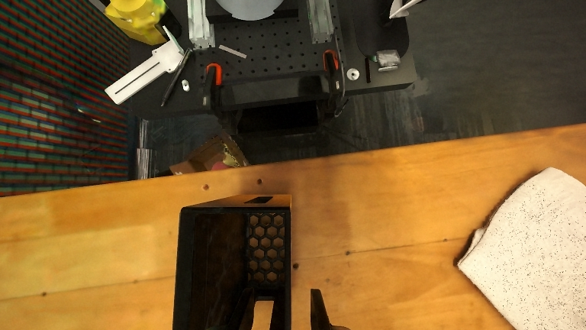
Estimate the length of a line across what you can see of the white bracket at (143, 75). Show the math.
Real size ≈ 17.1 cm
Edge pixels: (118, 104), (176, 41)
Size in pixels = √((176 - 118)² + (104 - 41)²) = 86 px
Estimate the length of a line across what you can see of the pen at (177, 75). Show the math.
Real size ≈ 13.0 cm
Edge pixels: (161, 106), (191, 49)
Size in pixels = √((191 - 161)² + (106 - 49)²) = 64 px
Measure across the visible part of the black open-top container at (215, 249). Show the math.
Real size ≈ 7.9 cm
Edge pixels: (176, 262), (291, 262)
Size in pixels = 291 - 176 = 115 px
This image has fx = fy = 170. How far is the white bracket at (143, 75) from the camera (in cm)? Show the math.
Distance = focal length × real size / size in pixels = 170 × 17.1 / 86 = 33.8 cm
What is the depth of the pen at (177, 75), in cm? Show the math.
Distance = focal length × real size / size in pixels = 170 × 13.0 / 64 = 34.5 cm
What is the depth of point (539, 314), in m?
0.223
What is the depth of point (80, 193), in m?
0.252
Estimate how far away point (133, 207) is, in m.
0.250
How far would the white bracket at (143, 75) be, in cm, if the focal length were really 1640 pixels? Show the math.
Distance = focal length × real size / size in pixels = 1640 × 17.1 / 86 = 326.1 cm
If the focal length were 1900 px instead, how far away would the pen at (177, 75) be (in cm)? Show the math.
Distance = focal length × real size / size in pixels = 1900 × 13.0 / 64 = 385.9 cm
